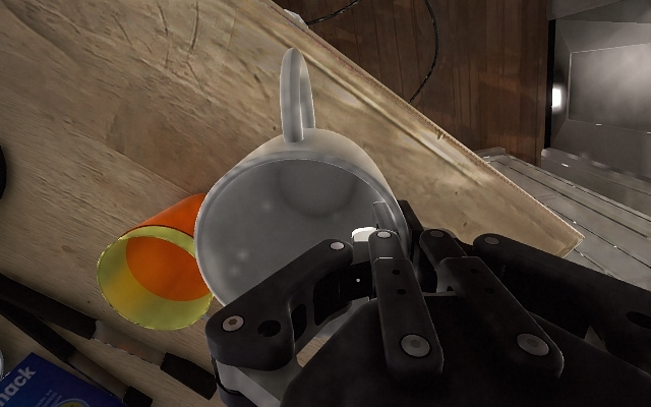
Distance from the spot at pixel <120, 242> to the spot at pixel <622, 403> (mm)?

around 256 mm

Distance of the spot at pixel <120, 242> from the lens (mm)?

around 222 mm

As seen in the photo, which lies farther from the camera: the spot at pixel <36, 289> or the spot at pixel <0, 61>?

the spot at pixel <36, 289>

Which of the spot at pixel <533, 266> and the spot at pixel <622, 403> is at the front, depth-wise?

the spot at pixel <622, 403>

